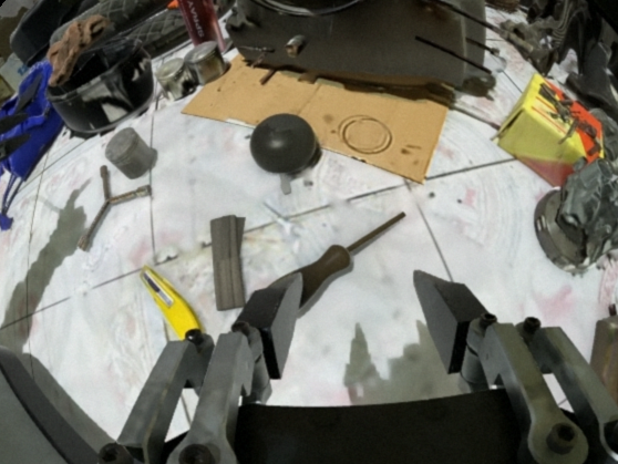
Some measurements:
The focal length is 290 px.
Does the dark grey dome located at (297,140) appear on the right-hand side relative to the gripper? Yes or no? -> No
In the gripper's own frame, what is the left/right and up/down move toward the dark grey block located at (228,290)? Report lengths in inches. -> Left: 4.7 inches / down: 2.6 inches
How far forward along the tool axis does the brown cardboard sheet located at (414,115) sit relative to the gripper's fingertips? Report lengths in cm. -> Approx. 26.3 centimetres
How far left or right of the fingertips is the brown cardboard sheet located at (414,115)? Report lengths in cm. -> Right: 8.7 centimetres
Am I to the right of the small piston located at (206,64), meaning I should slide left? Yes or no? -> Yes
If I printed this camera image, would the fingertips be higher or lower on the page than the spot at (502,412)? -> Higher
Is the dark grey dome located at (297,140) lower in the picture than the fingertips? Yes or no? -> No
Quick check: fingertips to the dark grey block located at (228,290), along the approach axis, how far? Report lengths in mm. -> Approx. 115 millimetres
